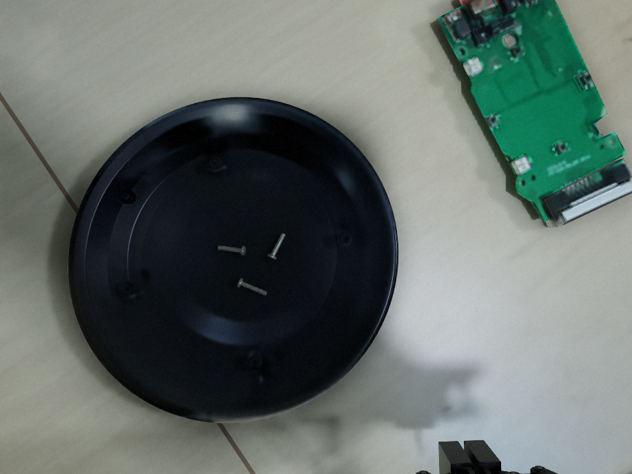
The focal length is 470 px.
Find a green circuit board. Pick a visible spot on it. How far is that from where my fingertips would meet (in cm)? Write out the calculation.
Where the fingertips would meet: pixel (458, 459), depth ≈ 18.8 cm
Green circuit board: pixel (512, 94), depth ≈ 23.0 cm
Forward = object depth − fingertip depth = 23.0 − 18.8 = 4.2 cm
Right of the fingertips ≈ 3.6 cm
Down from the fingertips ≈ -15.8 cm
Distance = √(forward² + right² + down²) = √(4.2² + 3.6² + (-15.8)²) = 16.7 cm
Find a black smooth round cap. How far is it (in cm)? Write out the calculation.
Location: (298, 182)
Edges: (68, 260), (398, 260)
Apparent span = 398 − 68 = 330 px
Real span ≈ 15.0 cm
Distance from the camera = focal length × real span / apparent span = 470 × 15.0 / 330 = 21.4 cm
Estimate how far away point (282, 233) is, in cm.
22.6
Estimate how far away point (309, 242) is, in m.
0.229
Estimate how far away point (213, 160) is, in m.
0.224
